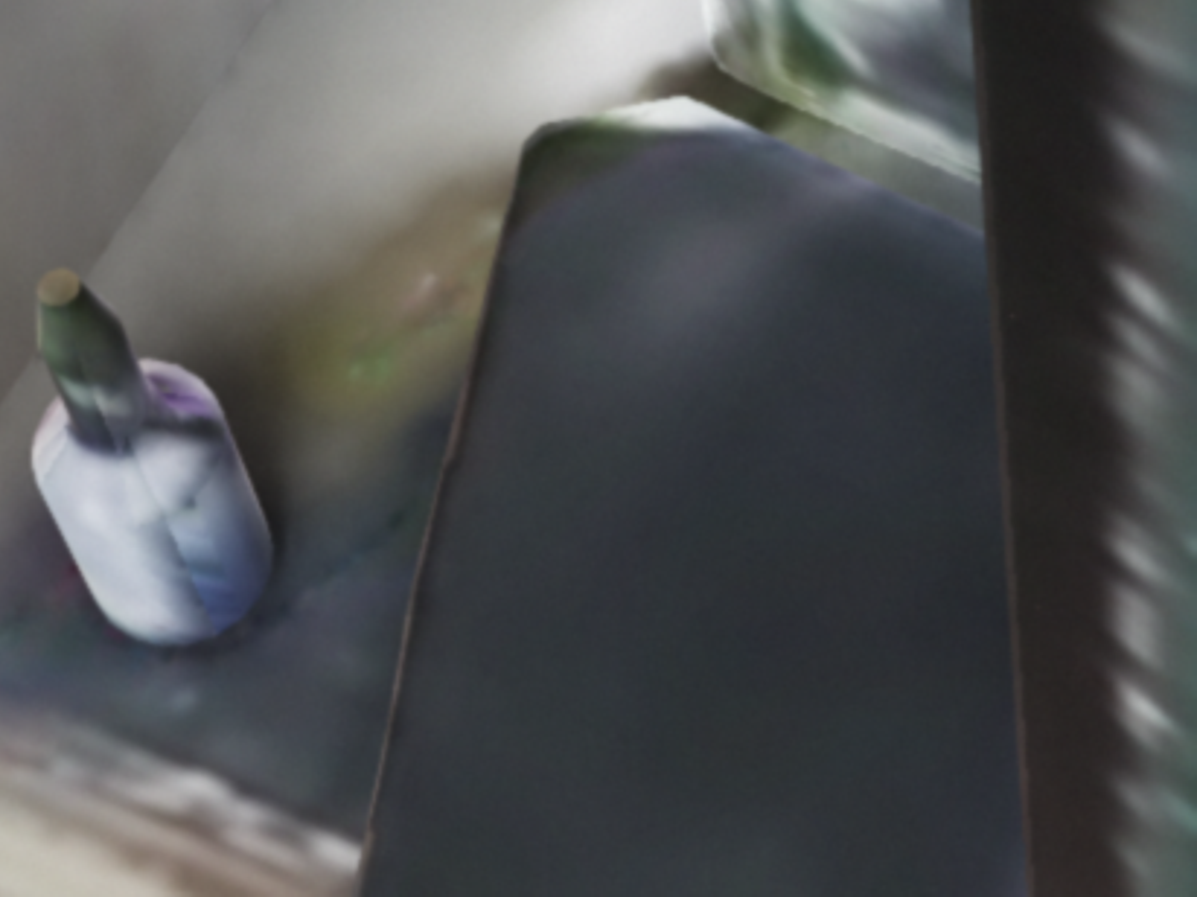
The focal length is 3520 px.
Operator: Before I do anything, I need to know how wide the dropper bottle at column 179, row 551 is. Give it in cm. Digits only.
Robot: 1.9
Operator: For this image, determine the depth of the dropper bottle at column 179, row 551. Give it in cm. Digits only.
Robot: 33.7
